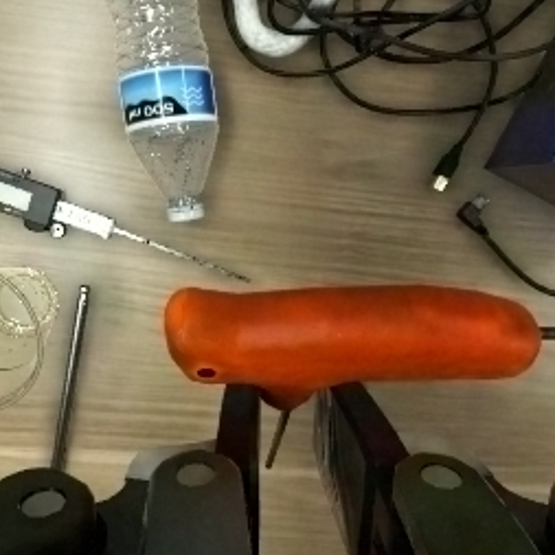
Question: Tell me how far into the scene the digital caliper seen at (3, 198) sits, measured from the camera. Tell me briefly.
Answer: Approximately 35.1 centimeters.

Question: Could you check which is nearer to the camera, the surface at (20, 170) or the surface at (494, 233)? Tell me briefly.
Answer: Going with the surface at (20, 170).

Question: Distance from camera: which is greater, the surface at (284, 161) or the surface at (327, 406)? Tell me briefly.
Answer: The surface at (284, 161), I'd say.

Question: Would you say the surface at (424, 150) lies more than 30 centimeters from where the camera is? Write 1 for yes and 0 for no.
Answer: 1

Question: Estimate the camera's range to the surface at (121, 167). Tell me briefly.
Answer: About 37.3 centimeters.

